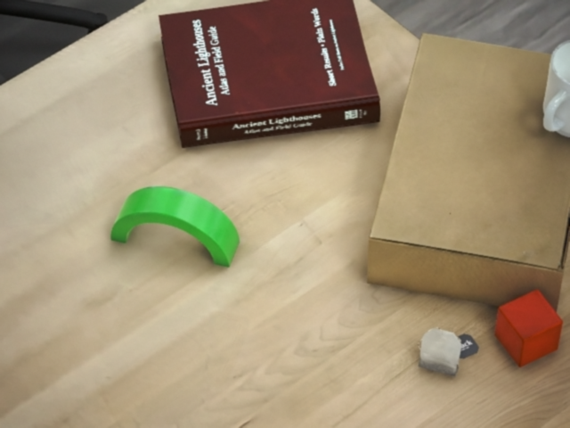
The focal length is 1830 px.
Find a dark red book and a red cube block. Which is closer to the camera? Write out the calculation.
Dark red book: pixel (257, 70), depth ≈ 222.1 cm
Red cube block: pixel (530, 325), depth ≈ 195.2 cm
Depths: 195.2 < 222.1
Answer: red cube block
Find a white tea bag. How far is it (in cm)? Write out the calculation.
Position in the image: (433, 345)
Opposite edges: (420, 347), (459, 355)
Size in pixels = √((459 − 420)² + (355 − 347)²) = 40 px
Real size ≈ 4.3 cm
Distance = focal length × real size ÷ size in pixels = 1830 × 4.3 ÷ 40 = 196.7 cm
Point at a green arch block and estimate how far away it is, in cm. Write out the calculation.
Position in the image: (155, 209)
Opposite edges: (121, 209), (238, 236)
Size in pixels = √((238 − 121)² + (236 − 209)²) = 120 px
Real size ≈ 13.7 cm
Distance = focal length × real size ÷ size in pixels = 1830 × 13.7 ÷ 120 = 208.9 cm
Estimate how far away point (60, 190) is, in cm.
215.4
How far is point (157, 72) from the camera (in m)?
2.275
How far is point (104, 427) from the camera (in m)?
1.941
